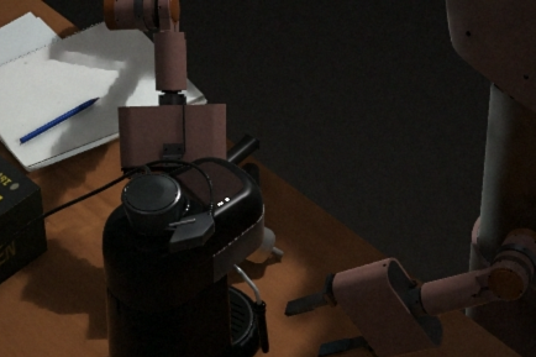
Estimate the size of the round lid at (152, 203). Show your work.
Real span ≈ 8.2 cm
Edges: (152, 172), (152, 235)
Span in the image = 235 - 172 = 63 px
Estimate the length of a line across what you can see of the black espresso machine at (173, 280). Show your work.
Real span ≈ 18.8 cm
Edges: (105, 283), (249, 278)
Span in the image = √((249 - 105)² + (283 - 278)²) = 144 px
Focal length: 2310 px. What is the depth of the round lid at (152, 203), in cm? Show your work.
Depth = focal length × real span / span in the image = 2310 × 8.2 / 63 = 300.7 cm
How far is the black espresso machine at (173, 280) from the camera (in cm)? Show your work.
Depth = focal length × real span / span in the image = 2310 × 18.8 / 144 = 301.6 cm
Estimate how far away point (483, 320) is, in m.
3.438
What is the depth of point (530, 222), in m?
3.254
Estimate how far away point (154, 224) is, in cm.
288.7
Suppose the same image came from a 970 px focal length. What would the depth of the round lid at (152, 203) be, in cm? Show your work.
Depth = focal length × real span / span in the image = 970 × 8.2 / 63 = 126.3 cm
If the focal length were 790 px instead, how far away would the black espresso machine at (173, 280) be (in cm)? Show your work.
Depth = focal length × real span / span in the image = 790 × 18.8 / 144 = 103.1 cm
